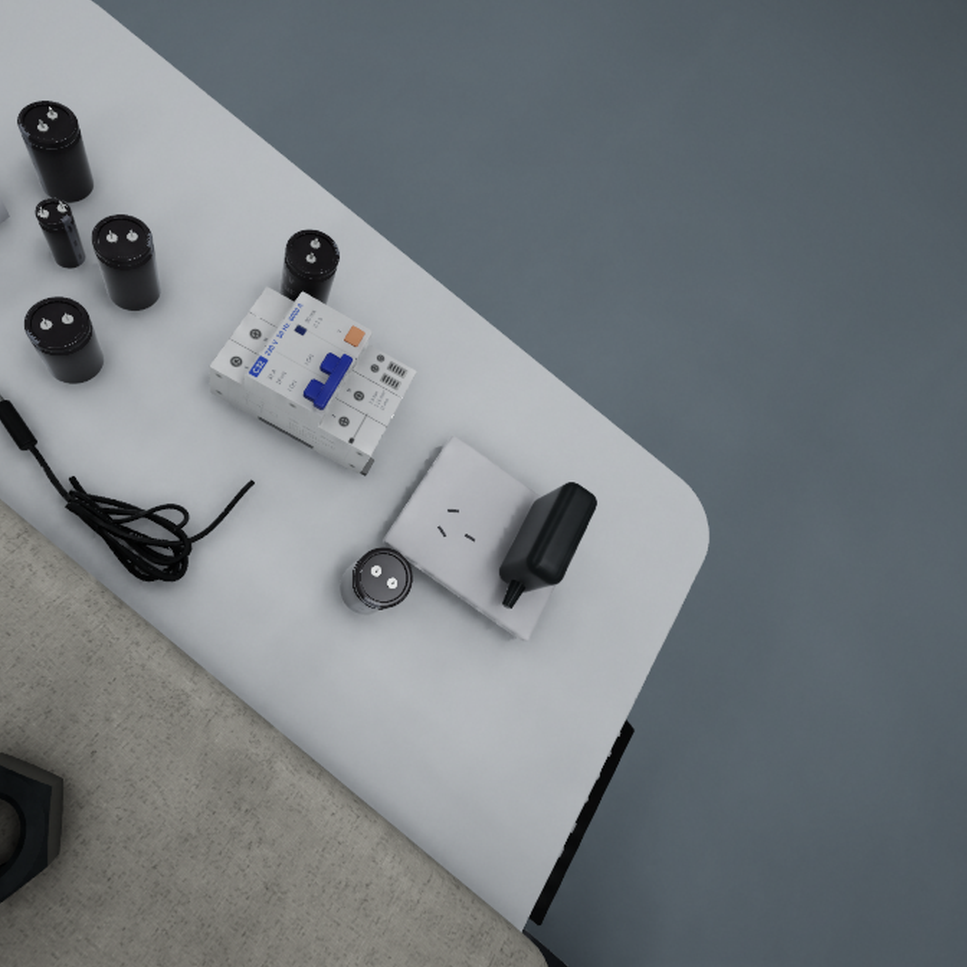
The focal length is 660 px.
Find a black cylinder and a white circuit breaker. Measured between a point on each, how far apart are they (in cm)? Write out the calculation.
Black cylinder: pixel (48, 318), depth ~ 33.4 cm
White circuit breaker: pixel (331, 406), depth ~ 36.5 cm
Offset across the image ~ 14.5 cm
Depth offset = 36.5 - 33.4 = 3.1 cm
Total distance = sqrt(offset across the image**2 + depth offset**2) = sqrt(14.5**2 + 3.1**2) = 14.8 cm
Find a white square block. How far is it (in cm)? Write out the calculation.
Position in the image: (446, 524)
Edges: (423, 479), (565, 572)
Apparent span = sqrt((565 - 423)**2 + (572 - 479)**2) = 170 px
Real span ~ 9.7 cm
Distance from the camera = focal length * real span / apparent span = 660 * 9.7 / 170 = 37.7 cm
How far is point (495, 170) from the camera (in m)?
1.480
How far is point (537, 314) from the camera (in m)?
1.373
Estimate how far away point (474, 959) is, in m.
0.286
